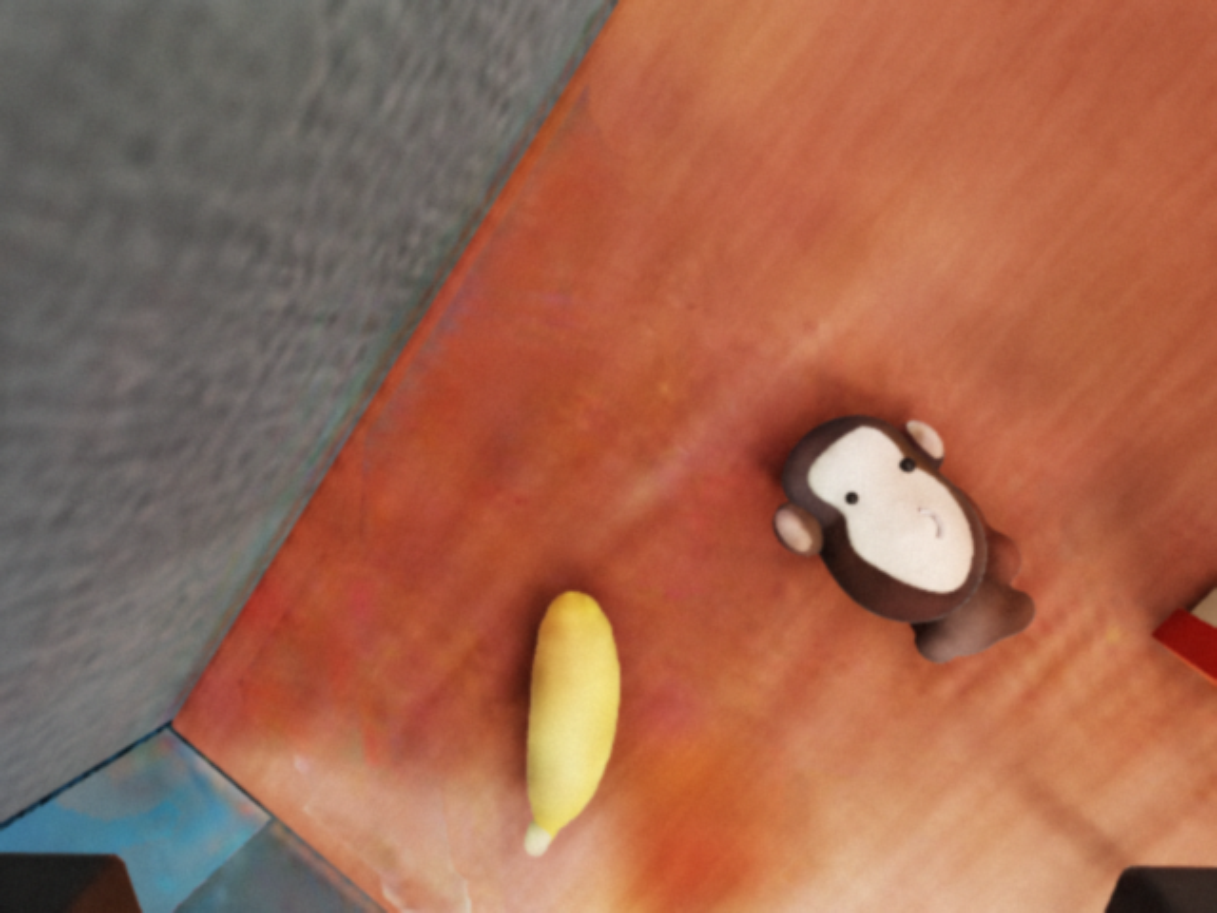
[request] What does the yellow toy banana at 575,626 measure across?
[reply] ~0.9 inches
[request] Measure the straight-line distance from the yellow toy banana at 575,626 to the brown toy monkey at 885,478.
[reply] ~3.2 inches
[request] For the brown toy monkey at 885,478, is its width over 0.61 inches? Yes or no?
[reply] yes
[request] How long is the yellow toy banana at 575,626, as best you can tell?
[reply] ~2.4 inches
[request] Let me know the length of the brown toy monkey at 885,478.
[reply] ~2.4 inches
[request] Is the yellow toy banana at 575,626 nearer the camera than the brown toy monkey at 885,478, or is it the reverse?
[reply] the brown toy monkey
